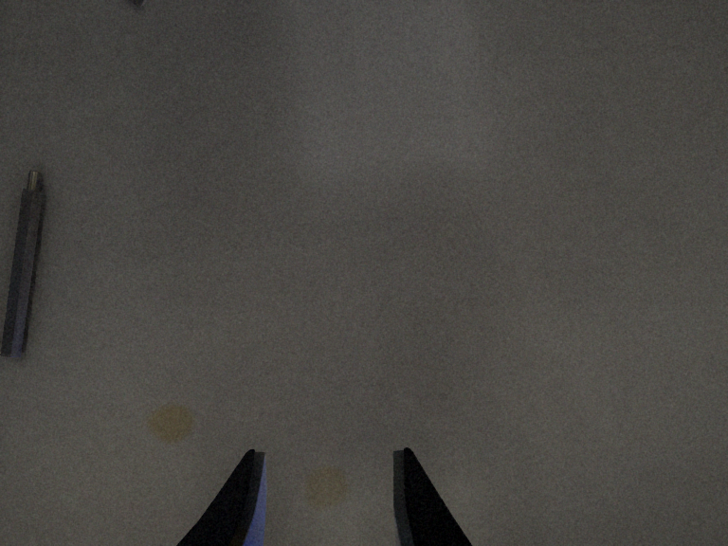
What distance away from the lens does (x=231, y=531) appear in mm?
88

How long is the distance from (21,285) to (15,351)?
0.02m

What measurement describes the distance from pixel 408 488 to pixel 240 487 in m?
0.03

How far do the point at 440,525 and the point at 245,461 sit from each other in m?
0.03

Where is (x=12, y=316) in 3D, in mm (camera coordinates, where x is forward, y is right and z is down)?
(165, -92, 11)

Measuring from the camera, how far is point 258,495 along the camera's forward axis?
3.76 inches

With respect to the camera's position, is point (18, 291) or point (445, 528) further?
point (18, 291)

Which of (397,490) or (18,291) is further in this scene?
(18,291)

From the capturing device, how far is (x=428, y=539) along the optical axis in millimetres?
84

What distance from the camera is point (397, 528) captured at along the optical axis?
8.7 centimetres

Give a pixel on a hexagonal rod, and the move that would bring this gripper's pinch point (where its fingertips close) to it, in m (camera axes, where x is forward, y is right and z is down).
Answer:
(31, 216), offset (0.057, -0.080, -0.047)

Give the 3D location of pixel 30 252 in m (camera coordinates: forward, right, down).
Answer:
(0.166, -0.088, -0.005)

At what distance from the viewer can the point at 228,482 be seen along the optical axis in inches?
3.84

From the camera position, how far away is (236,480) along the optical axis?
0.322 ft

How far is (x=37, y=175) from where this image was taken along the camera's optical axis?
165mm

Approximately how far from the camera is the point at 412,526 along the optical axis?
87 mm
